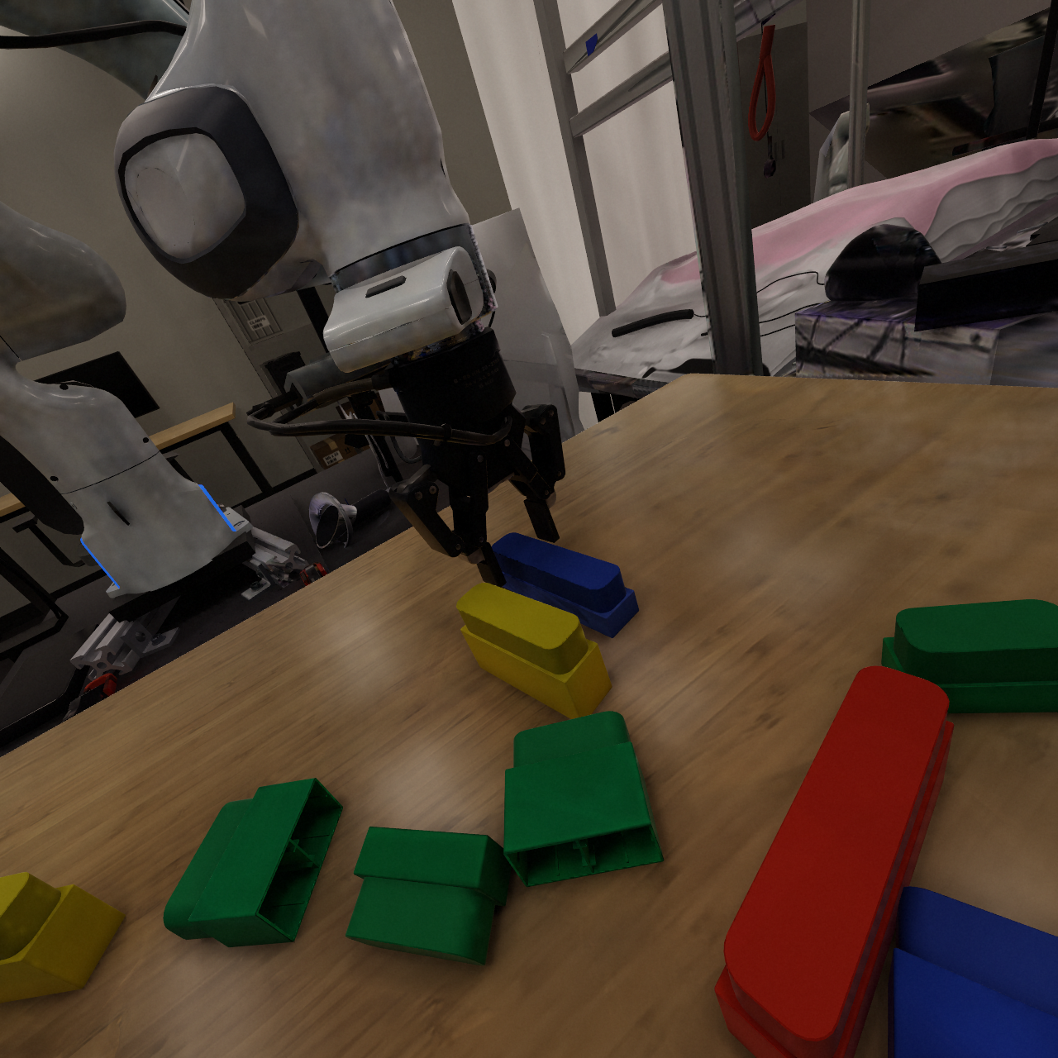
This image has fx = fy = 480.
Operator: How long is the yellow block at (x=532, y=655) please, in m? Just the number.
Robot: 0.109
Operator: I'm curious how wide the green block at (x=219, y=901) is. In m, please. Just the number.
Robot: 0.065
Operator: What distance is the green block at (x=219, y=901) from the camera at, in m? Just the number.
Robot: 0.222
